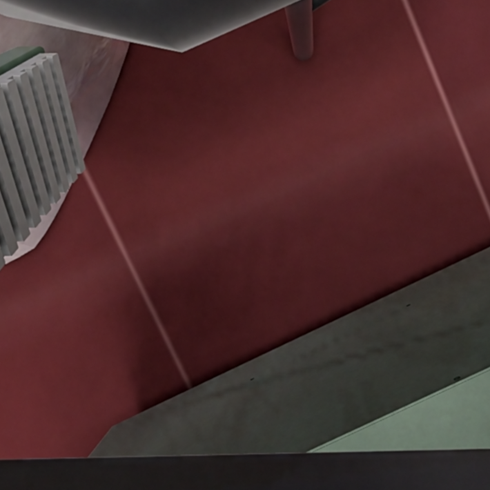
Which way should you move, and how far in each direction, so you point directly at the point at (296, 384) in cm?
1.5 left / 31.4 down
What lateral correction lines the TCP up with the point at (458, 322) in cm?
11.2 right
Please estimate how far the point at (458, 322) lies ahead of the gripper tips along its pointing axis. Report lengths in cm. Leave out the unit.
22.9
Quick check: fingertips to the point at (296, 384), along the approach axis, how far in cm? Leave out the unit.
23.6
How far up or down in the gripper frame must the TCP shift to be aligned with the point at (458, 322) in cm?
24.6 down
